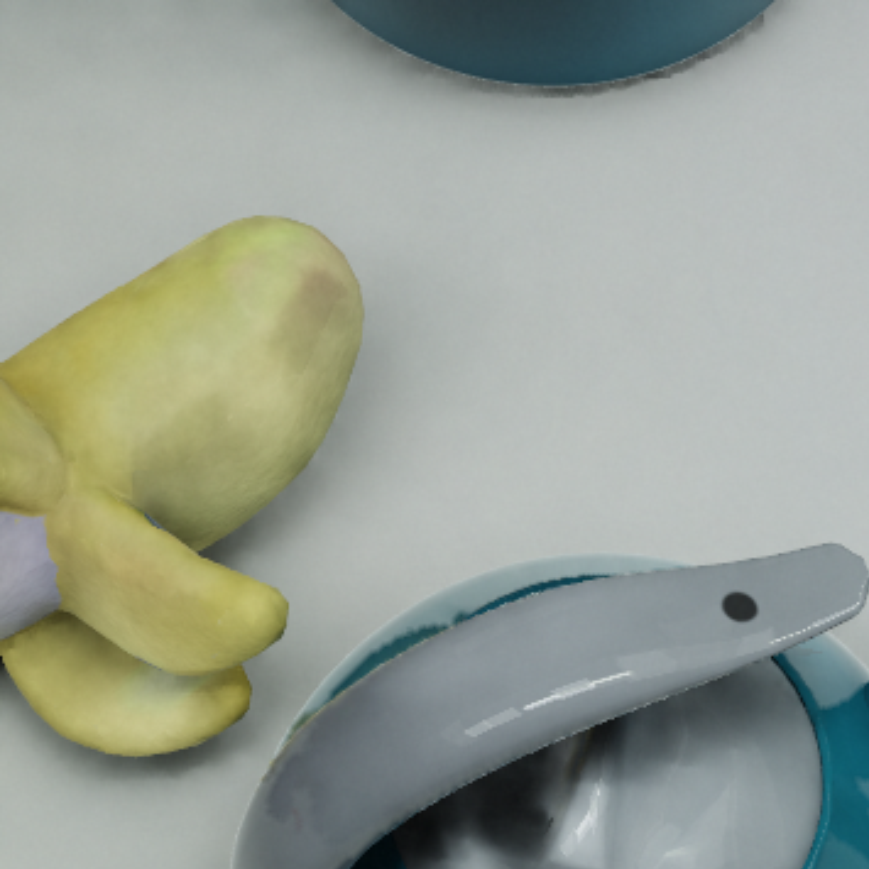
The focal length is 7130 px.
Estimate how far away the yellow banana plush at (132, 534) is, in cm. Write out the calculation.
Physical size ≈ 8.8 cm
Opposite edges: (77, 741), (214, 230)
Apparent size = √((214 − 77)² + (741 − 230)²) = 529 px
Depth = focal length × physical size ÷ apparent size = 7130 × 8.8 ÷ 529 = 118.6 cm
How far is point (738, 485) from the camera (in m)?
1.227
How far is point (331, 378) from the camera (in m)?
1.182
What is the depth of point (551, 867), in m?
1.102
